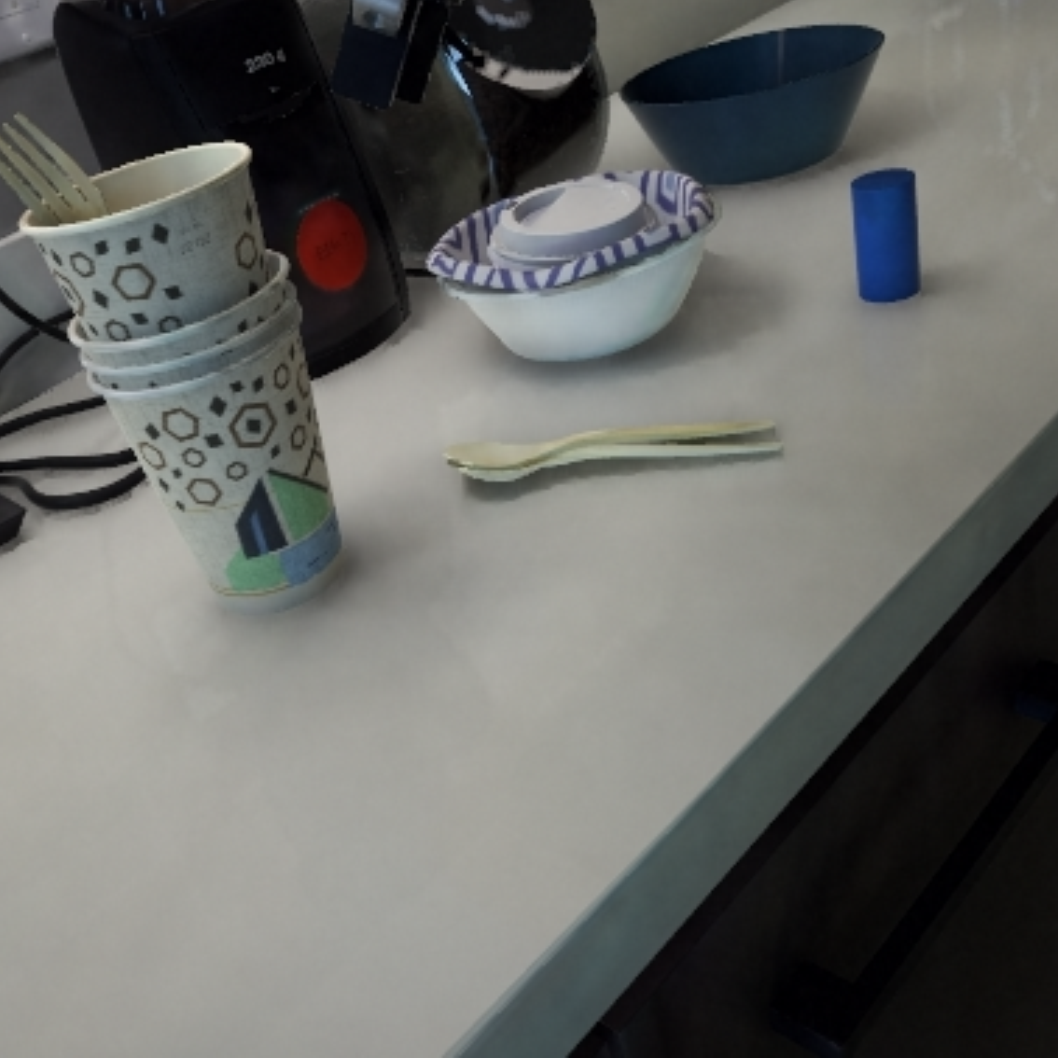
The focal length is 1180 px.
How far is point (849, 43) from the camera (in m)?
0.827
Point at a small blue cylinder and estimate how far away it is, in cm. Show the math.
Location: (897, 222)
Edge pixels: (882, 170), (889, 302)
Size in pixels = √((889 − 882)² + (302 − 170)²) = 132 px
Real size ≈ 6.4 cm
Depth = focal length × real size ÷ size in pixels = 1180 × 6.4 ÷ 132 = 57.2 cm
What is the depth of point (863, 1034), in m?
0.403
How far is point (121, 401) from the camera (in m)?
0.443
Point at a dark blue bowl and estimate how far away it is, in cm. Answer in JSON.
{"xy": [681, 99], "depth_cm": 88.2}
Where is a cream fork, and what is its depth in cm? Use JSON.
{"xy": [60, 180], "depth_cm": 43.0}
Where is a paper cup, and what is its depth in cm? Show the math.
Location: (110, 275)
Edge pixels: (56, 278), (257, 211)
Size in pixels = √((257 − 56)² + (278 − 211)²) = 212 px
Real size ≈ 7.6 cm
Depth = focal length × real size ÷ size in pixels = 1180 × 7.6 ÷ 212 = 42.3 cm
